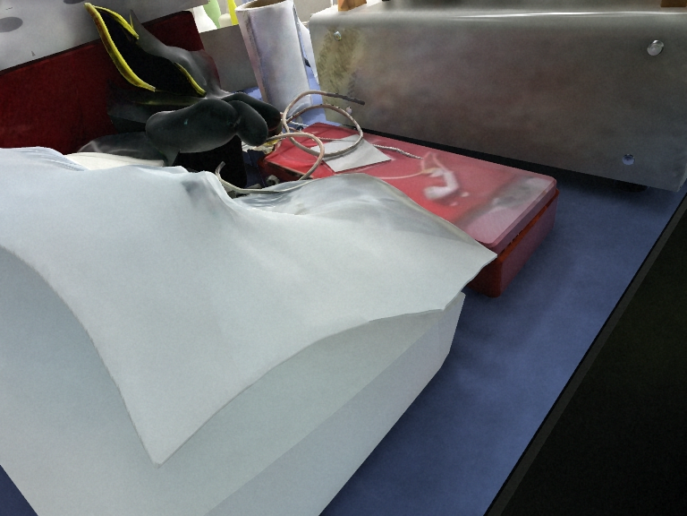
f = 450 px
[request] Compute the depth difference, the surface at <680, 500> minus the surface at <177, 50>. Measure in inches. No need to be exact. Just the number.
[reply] 13
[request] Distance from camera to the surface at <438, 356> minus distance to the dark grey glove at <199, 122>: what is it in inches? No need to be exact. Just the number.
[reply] -3
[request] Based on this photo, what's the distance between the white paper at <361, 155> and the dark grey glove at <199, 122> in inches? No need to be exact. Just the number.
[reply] 4
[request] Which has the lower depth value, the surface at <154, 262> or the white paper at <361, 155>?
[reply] surface at <154, 262>
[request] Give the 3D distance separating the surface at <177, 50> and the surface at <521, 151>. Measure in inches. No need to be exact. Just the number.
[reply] 11
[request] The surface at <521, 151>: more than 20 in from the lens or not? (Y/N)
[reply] N
